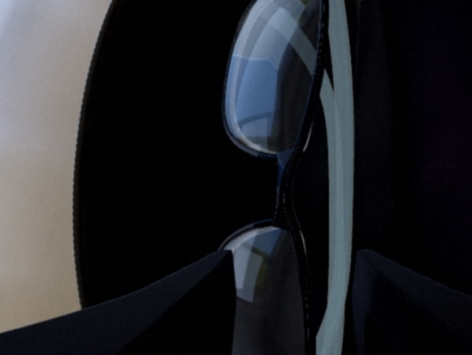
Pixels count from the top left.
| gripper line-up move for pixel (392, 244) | 2.3 cm right / 0.4 cm up. |
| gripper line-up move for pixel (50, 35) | 18.9 cm left / 6.7 cm up. |
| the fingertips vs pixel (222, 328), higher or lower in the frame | Higher. |
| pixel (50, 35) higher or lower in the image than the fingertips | Higher. |
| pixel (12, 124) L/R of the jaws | Left. |
